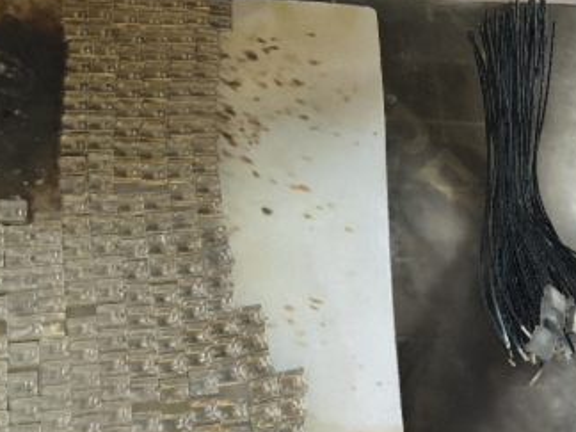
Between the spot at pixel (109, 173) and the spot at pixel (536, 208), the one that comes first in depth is the spot at pixel (109, 173).
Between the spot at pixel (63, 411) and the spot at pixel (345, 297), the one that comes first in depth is the spot at pixel (63, 411).
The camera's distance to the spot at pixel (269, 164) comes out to 0.419 metres.
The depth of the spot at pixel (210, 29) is 0.441 metres.
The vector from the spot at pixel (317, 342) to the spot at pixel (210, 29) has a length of 0.217 metres.
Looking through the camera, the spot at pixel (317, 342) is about 0.384 metres away.
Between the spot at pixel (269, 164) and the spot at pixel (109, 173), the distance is 0.099 metres.
